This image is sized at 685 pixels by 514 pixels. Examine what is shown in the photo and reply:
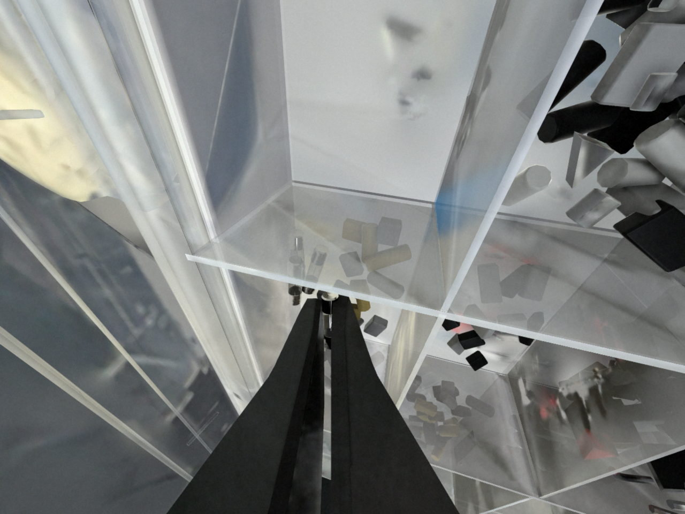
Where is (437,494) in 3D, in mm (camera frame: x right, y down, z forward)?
(13, 33, 34)

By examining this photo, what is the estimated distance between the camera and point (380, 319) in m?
0.093

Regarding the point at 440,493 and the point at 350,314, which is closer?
the point at 440,493

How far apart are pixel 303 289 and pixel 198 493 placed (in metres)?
0.057

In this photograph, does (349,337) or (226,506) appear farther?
(349,337)

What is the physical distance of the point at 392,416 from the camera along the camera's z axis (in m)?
0.043

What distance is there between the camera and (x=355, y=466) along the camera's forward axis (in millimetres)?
37

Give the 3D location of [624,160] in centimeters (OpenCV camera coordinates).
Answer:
(5.0, -1.7, 4.3)

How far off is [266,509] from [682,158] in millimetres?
81

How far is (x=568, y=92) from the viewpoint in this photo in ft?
0.145

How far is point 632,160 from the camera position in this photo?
0.141ft

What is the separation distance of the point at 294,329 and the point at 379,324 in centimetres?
4.0

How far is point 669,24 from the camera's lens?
3.2cm

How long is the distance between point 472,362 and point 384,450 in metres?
0.064

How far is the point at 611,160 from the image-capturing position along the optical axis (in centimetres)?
4.5

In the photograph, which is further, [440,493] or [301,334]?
[301,334]

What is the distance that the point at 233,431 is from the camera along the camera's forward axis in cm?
4.2
